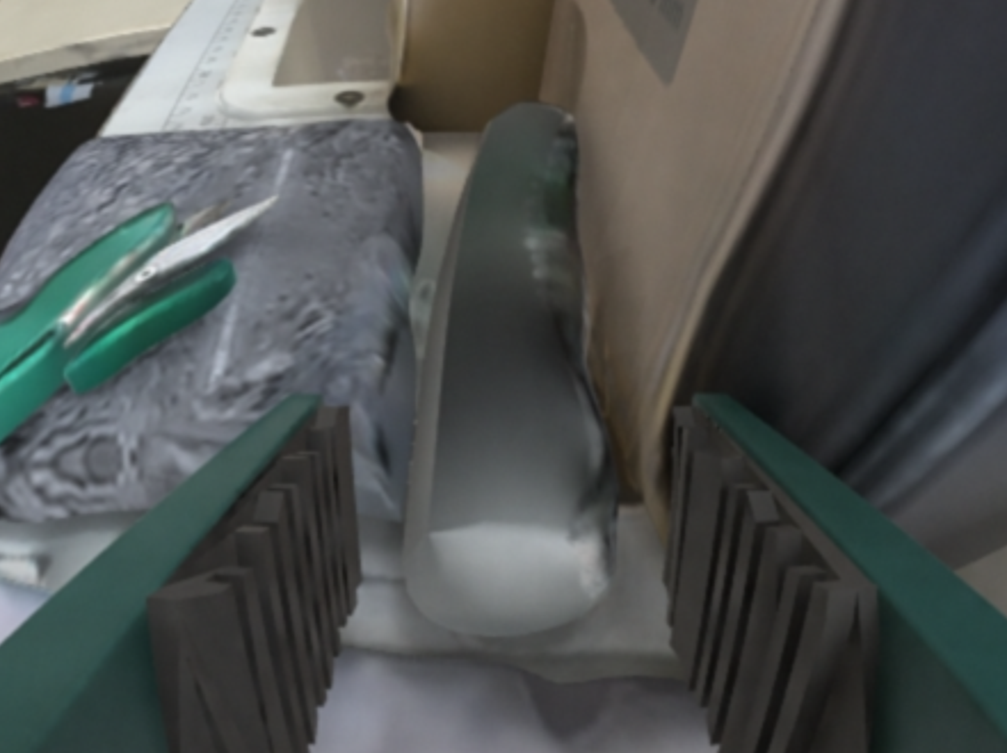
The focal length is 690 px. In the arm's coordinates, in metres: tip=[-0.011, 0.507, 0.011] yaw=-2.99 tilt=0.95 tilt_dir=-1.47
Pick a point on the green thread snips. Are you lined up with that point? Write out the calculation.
Green thread snips: pixel (78, 304)
Going straight down, the gripper lands at: (493, 582)
Offset right in the image ≈ -0.072 m
Offset up in the image ≈ 0.035 m
Image right, in the arm's axes = (cos(yaw), sin(yaw)) = (cos(-2.99), sin(-2.99)) = (-0.989, -0.151)
Image up, in the arm's axes = (-sin(yaw), cos(yaw)) = (0.151, -0.989)
Move = offset right × image right + offset up × image up = -0.072 × (-0.989, -0.151) + 0.035 × (0.151, -0.989) = (0.076, -0.024) m
New position = tip + move = (-0.011, 0.507) + (0.076, -0.024) = (0.065, 0.483) m
Length of the move = √(0.076² + (-0.024)²) = 0.080 m
Lined up (within 0.02 m)? 0.080 ≥ 0.02, so no
